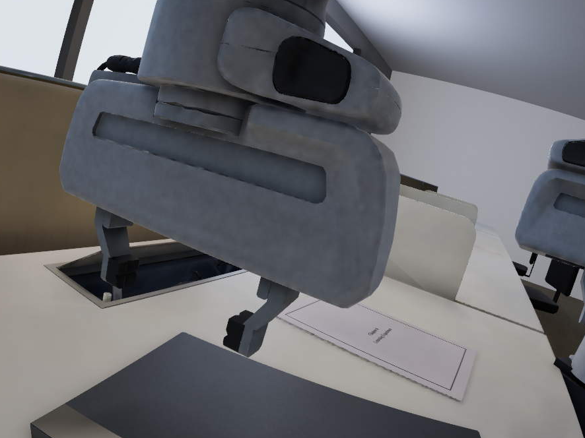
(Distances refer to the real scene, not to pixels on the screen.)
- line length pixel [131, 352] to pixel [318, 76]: 35.8 cm
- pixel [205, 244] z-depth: 19.5 cm
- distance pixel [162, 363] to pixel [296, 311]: 29.2 cm
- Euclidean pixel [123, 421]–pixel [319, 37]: 28.7 cm
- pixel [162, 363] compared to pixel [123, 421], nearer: pixel [123, 421]
